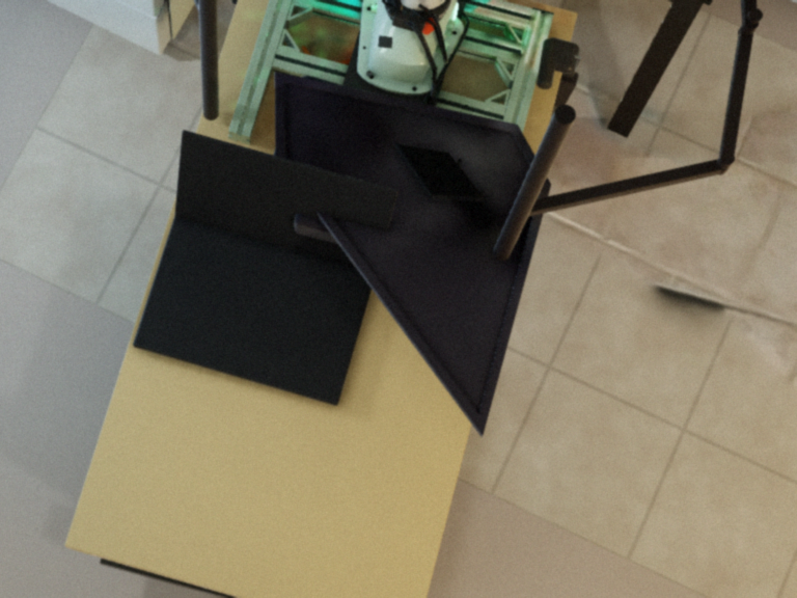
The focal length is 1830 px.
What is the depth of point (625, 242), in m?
4.014
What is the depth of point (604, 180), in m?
4.054
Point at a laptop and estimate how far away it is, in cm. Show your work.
Location: (241, 211)
Edges: (230, 375), (291, 159)
Size in the image = sqrt((291 - 230)**2 + (375 - 159)**2) = 224 px
Actual size ~ 40.0 cm
Depth = focal length * actual size / size in the image = 1830 * 40.0 / 224 = 326.8 cm
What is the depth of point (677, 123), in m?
4.096
